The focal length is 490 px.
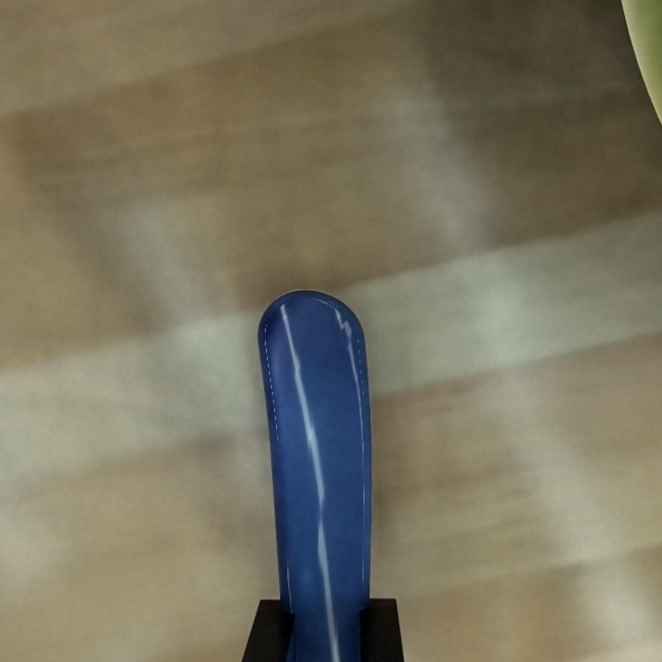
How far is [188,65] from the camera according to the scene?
0.351 feet

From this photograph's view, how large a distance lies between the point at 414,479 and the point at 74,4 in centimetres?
12.7

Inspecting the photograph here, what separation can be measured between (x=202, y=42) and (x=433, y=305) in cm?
7.4

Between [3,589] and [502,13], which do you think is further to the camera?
[3,589]

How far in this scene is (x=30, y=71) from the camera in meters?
0.109

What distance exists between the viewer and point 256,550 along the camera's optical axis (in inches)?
4.79

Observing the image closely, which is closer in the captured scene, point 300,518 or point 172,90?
point 300,518

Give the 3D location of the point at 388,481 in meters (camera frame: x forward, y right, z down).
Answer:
(0.118, 0.014, 0.036)

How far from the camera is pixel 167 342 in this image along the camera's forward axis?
0.115 metres

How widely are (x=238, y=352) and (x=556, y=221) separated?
7.7 cm

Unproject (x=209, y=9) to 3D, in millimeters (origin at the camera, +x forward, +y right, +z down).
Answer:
(105, -25, -67)

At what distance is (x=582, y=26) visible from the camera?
102 millimetres

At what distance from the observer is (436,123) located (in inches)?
4.18

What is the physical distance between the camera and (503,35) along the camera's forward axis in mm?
103

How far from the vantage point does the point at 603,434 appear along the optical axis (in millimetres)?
114

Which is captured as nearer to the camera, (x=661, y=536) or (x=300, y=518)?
(x=300, y=518)

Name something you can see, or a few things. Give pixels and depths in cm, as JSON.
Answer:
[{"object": "blue plastic utensil", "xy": [306, 342], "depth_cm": 8.0}]

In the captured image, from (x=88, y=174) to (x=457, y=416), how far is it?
0.099 meters
